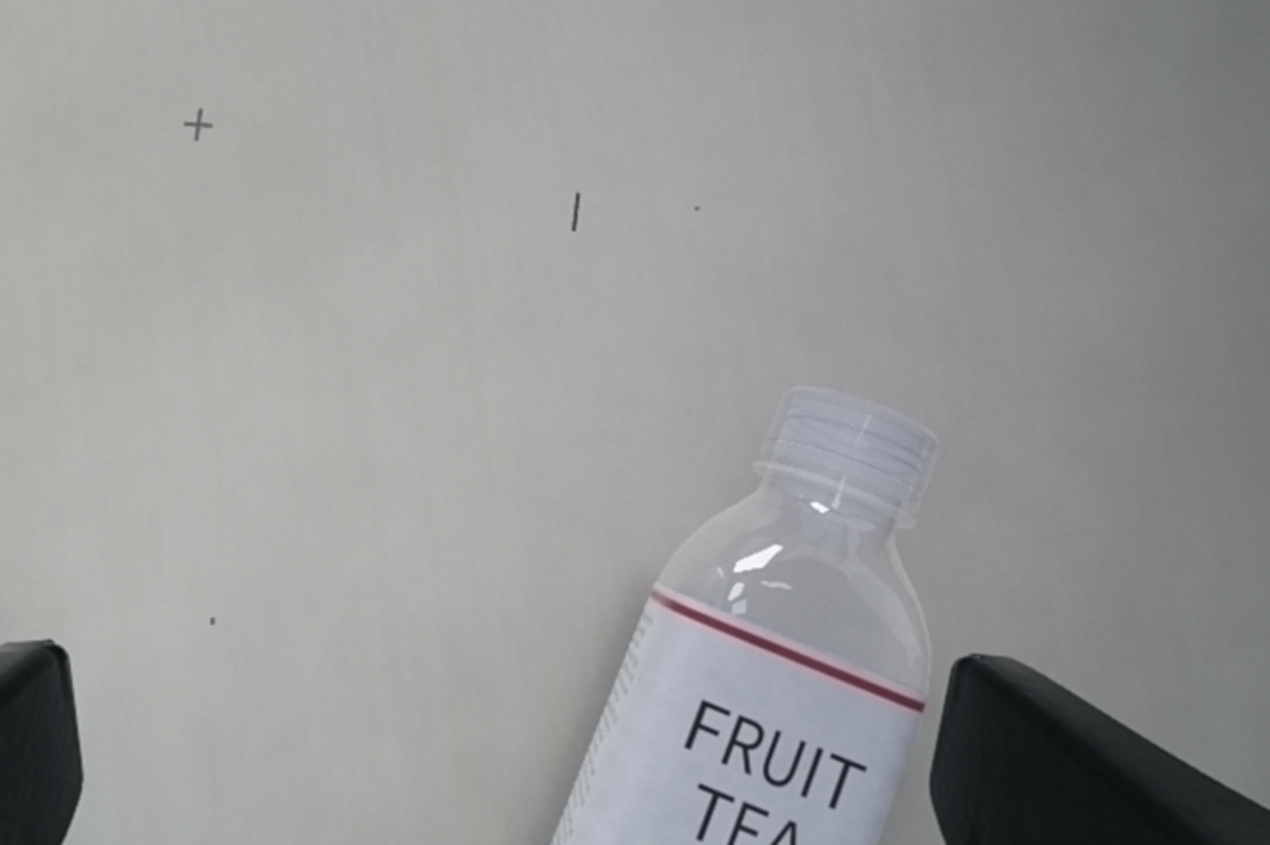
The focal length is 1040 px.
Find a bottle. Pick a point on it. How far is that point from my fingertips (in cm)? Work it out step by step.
Where the fingertips would meet: at (520, 719), depth ≈ 11.8 cm
Bottle: at (781, 687), depth ≈ 21.7 cm
Forward = object depth − fingertip depth = 21.7 − 11.8 = 9.9 cm
Right of the fingertips ≈ 5.1 cm
Down from the fingertips ≈ 2.2 cm
Straight-line distance = √(forward² + right² + down²) = √(9.9² + 5.1² + 2.2²) = 11.4 cm
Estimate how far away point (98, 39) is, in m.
0.291
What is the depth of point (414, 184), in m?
0.288
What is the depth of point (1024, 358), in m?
0.286
